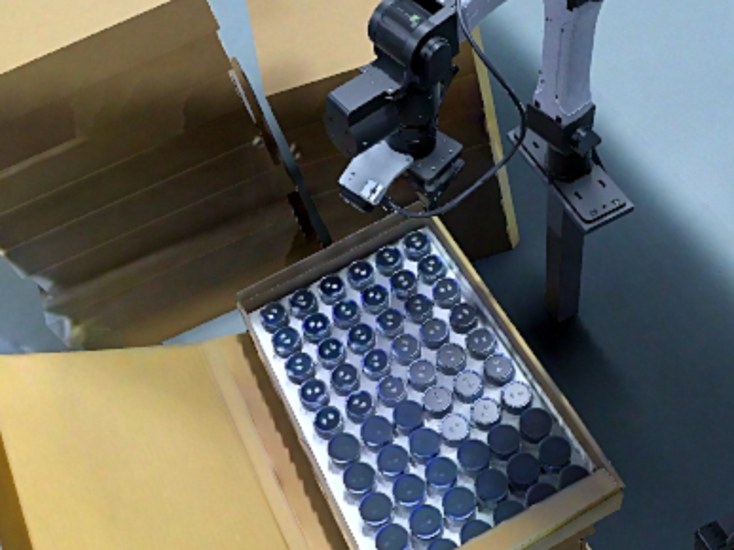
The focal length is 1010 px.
depth from camera for the brown cardboard box at (573, 528)
(in m)
1.17
how far away is point (596, 372) from the camera in this shot
(in m)
1.70
Pick the farther one: point (76, 384) or point (245, 129).
point (245, 129)
Report the depth value at point (611, 73). (in m)
2.04
Figure out the depth difference between point (321, 291) and the closer point (380, 169)
(in m)
0.26
How far off is point (569, 50) from whoever took this picture? (in m)
1.20
